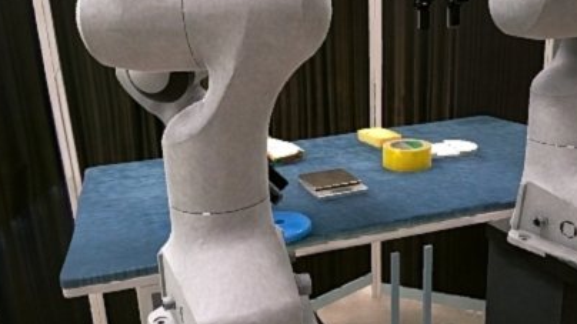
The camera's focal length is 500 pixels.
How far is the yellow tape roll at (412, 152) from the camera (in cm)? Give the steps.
Actual size ≈ 10.4 cm
Edges: (382, 154), (430, 154)
Size in pixels = 430 − 382 = 48 px
Depth = focal length × actual size / size in pixels = 500 × 10.4 / 48 = 108.3 cm
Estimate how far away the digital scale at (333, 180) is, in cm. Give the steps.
Actual size ≈ 10.9 cm
Edges: (304, 188), (358, 179)
Size in pixels = √((358 − 304)² + (188 − 179)²) = 55 px
Depth = focal length × actual size / size in pixels = 500 × 10.9 / 55 = 99.1 cm
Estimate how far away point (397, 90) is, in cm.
171.9
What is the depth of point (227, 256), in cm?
49.4
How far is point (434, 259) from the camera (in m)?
1.818
